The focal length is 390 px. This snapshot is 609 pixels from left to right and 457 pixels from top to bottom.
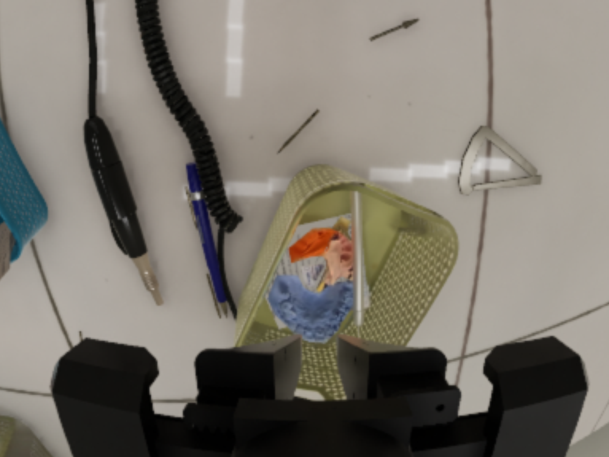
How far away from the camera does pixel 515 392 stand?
0.10 meters

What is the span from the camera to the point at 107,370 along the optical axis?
0.364ft

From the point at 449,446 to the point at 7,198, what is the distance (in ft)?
1.05

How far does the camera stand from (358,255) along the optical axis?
0.33 m

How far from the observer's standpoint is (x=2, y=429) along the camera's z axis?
370mm

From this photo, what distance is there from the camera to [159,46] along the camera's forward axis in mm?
253

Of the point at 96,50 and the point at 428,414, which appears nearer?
the point at 428,414

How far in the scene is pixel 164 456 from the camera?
11.3 centimetres

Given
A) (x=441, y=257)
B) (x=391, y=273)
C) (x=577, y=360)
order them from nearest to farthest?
1. (x=577, y=360)
2. (x=441, y=257)
3. (x=391, y=273)

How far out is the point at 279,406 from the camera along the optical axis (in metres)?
0.10

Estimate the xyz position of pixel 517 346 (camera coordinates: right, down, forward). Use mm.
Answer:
(75, 45, 123)

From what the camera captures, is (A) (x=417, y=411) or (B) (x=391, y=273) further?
(B) (x=391, y=273)

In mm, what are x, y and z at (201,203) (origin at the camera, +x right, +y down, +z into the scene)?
(-84, -19, 310)

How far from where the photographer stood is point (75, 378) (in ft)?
0.35

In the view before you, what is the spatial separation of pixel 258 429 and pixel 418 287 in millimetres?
234

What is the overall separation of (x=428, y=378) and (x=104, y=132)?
0.890ft

